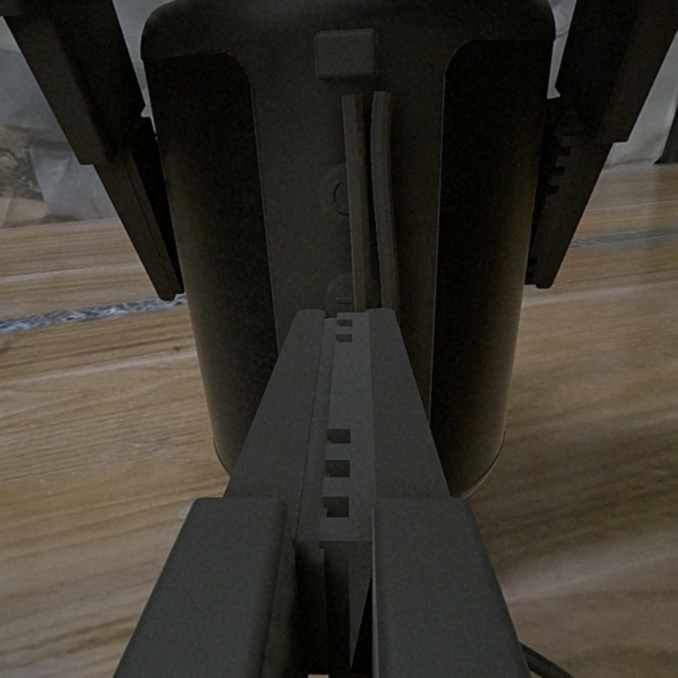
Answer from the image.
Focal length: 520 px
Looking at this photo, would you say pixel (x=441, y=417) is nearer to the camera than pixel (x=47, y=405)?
yes

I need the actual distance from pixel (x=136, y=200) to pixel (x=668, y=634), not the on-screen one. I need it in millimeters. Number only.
168

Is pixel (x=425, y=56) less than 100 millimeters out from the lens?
yes

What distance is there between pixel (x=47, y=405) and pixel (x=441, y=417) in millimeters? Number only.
212

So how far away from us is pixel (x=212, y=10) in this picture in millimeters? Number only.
73

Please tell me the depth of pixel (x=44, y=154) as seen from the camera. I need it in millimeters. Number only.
514

